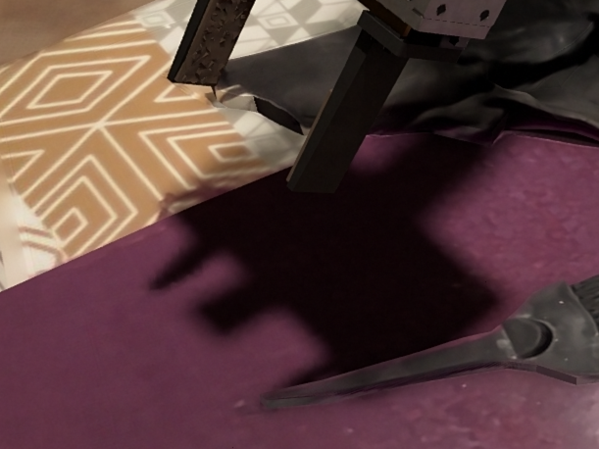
Operator: Along the viewing direction, how far away is the spot at x=483, y=69 in inches? Leave out the unit.
Robot: 44.5
Operator: Tell me the distance between the spot at x=483, y=69 and the black brush at x=574, y=339. Report lengths in inches. Leave out the unit.
Robot: 7.0
Operator: So how far is the spot at x=501, y=326 from the spot at x=598, y=62 in inches? Leave out the unit.
Robot: 7.6
Operator: At what distance from the camera does the spot at x=458, y=42 appear in inches? Leave out the unit.
Robot: 34.2
Operator: Distance between the spot at x=491, y=82 and the spot at x=442, y=349 please
Report lengths in inches. Leave out the unit.
Robot: 6.7
Operator: Now find how far the spot at x=458, y=42 is from the spot at x=504, y=368. Report lengths in inches. Leave out the unit.
Robot: 8.0
